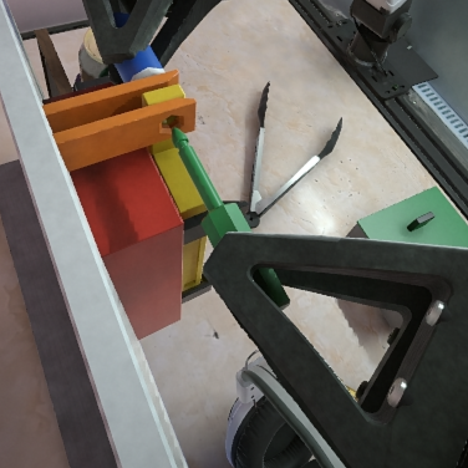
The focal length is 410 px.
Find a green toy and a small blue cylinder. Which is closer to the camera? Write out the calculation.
Green toy: pixel (220, 219), depth ≈ 13.6 cm
Small blue cylinder: pixel (131, 71), depth ≈ 16.6 cm
Depths: 13.6 < 16.6
Closer to the camera: green toy
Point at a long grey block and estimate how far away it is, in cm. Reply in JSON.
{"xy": [88, 273], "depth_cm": 11.6}
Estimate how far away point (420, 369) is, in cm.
9.3
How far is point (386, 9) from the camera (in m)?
0.61
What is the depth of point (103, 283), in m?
0.12
